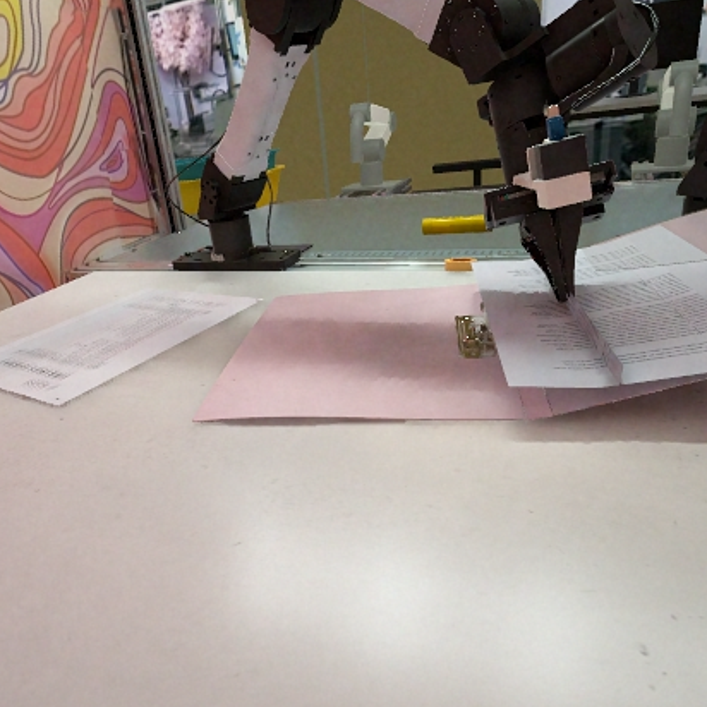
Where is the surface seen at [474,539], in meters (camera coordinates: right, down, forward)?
(0.060, 0.097, 0.322)

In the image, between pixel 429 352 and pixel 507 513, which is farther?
pixel 429 352

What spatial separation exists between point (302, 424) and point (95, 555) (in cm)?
17.3

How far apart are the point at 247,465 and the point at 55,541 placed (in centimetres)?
12.6

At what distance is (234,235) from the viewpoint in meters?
0.891

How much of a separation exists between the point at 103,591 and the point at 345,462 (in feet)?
0.543

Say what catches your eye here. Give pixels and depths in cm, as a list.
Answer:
- pink folder (306, 333): 59.9 cm

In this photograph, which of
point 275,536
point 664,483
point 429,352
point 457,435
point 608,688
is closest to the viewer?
point 608,688

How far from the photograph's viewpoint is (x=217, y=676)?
248 millimetres

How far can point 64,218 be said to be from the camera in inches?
38.66

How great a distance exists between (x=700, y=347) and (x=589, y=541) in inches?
7.28

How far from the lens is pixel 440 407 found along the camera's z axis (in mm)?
451

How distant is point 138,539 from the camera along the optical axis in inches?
13.11

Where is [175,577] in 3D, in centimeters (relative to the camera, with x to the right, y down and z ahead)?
(-9.4, 11.7, 30.4)

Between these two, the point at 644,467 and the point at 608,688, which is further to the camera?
the point at 644,467

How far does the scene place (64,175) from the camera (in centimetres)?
97.5

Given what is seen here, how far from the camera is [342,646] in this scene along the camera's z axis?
0.860ft

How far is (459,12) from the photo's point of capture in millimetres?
543
